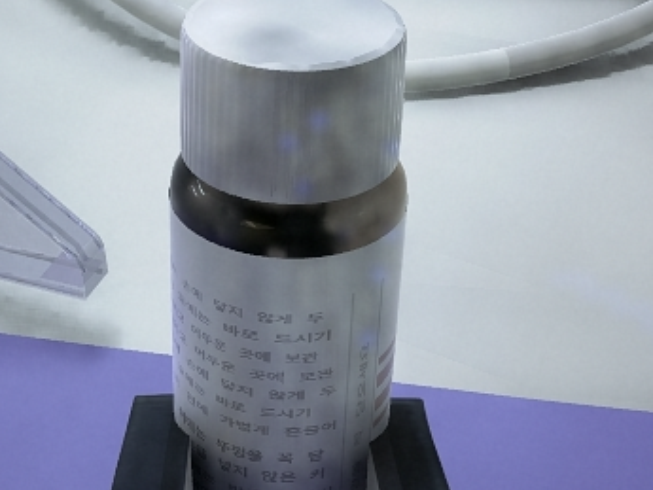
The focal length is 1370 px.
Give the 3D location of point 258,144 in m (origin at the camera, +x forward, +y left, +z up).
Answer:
(0.122, 0.006, 0.009)

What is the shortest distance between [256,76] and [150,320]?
0.140 m

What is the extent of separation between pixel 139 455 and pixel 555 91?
0.667 feet

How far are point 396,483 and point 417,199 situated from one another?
6.07 inches

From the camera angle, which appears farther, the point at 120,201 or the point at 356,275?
the point at 120,201

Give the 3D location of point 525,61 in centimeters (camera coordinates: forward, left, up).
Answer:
(32.0, -4.6, 4.3)

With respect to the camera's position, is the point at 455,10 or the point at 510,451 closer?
the point at 510,451

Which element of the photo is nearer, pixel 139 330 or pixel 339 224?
pixel 339 224

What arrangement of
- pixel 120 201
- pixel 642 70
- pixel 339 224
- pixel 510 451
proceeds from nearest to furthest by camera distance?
pixel 339 224 < pixel 510 451 < pixel 120 201 < pixel 642 70

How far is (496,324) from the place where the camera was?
0.843ft

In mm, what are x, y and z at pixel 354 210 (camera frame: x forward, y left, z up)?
(128, -3, 3)

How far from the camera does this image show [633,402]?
0.243 metres

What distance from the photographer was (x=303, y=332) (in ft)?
0.432

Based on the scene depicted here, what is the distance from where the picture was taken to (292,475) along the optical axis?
0.465 ft

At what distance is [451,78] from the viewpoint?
1.038 feet

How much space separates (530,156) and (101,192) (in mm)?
93

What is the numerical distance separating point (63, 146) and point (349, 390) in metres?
0.172

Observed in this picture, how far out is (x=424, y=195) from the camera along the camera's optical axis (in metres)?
0.288

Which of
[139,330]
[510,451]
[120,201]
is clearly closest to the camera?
[510,451]

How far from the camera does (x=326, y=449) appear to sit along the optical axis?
0.463ft

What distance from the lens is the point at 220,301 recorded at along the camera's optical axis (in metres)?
0.132

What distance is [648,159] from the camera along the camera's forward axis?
302mm
